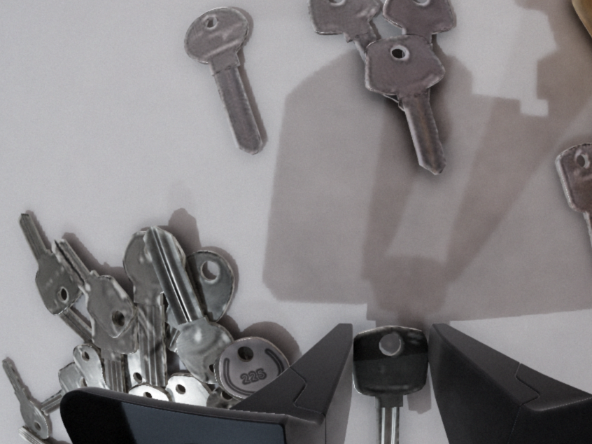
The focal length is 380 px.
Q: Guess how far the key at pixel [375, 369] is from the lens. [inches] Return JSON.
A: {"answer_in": 4}
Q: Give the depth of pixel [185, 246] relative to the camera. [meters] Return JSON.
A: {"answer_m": 0.12}
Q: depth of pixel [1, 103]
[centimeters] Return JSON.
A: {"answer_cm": 14}
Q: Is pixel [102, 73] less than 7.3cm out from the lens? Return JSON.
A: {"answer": false}
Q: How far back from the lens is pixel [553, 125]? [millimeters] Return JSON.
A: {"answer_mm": 103}
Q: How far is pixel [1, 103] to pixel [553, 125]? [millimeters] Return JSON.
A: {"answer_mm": 232}
